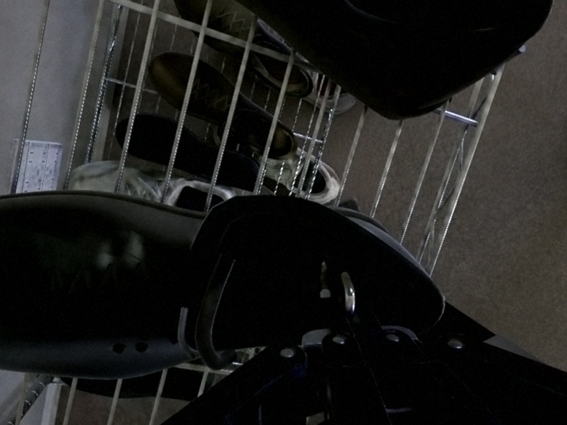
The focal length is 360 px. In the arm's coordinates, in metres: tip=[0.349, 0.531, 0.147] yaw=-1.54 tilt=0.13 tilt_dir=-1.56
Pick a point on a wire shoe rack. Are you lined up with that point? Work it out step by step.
Wire shoe rack: at (237, 41)
Spot straight below the gripper: (304, 271)
Error right in the image ≈ -0.033 m
Error up in the image ≈ 0.151 m
Image right, in the arm's axes = (cos(yaw), sin(yaw)) = (cos(-1.54), sin(-1.54)) = (0.031, -1.000)
Image up, in the arm's axes = (-sin(yaw), cos(yaw)) = (1.000, 0.031)
Move = error right × image right + error up × image up = -0.033 × (0.031, -1.000) + 0.151 × (1.000, 0.031) = (0.150, 0.038) m
Goal = tip + move = (0.349, 0.531) + (0.150, 0.038) = (0.499, 0.569) m
Length of the move = √(0.150² + 0.038²) = 0.155 m
Lined up (within 0.02 m)? 0.155 ≥ 0.02, so no
